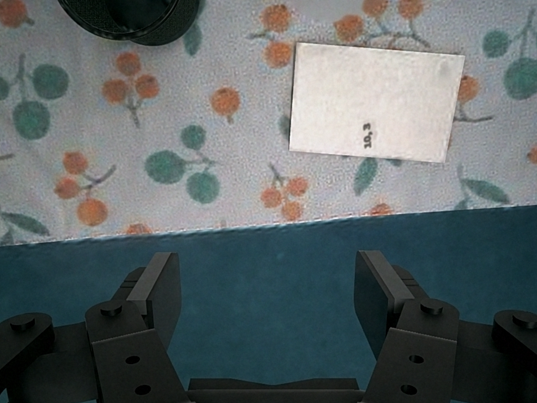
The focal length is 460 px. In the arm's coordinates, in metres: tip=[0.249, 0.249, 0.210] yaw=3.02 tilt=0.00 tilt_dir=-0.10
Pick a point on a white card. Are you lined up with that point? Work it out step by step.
White card: pixel (396, 91)
Spot straight below the gripper: (262, 151)
Gap right in the image ≈ 0.116 m
Gap up in the image ≈ 0.050 m
Image right, in the arm's axes = (cos(yaw), sin(yaw)) = (cos(3.02), sin(3.02)) = (-0.993, 0.121)
Image up, in the arm's axes = (-sin(yaw), cos(yaw)) = (-0.121, -0.993)
Move = gap right * image right + gap up * image up = 0.116 * (-0.993, 0.121) + 0.050 * (-0.121, -0.993) = (-0.121, -0.036) m
New position = tip + move = (0.249, 0.249) + (-0.121, -0.036) = (0.128, 0.213) m
Distance to move = sqrt((-0.121)^2 + (-0.036)^2) = 0.126 m
Lined up (within 0.02 m)? 0.126 >= 0.02, so no
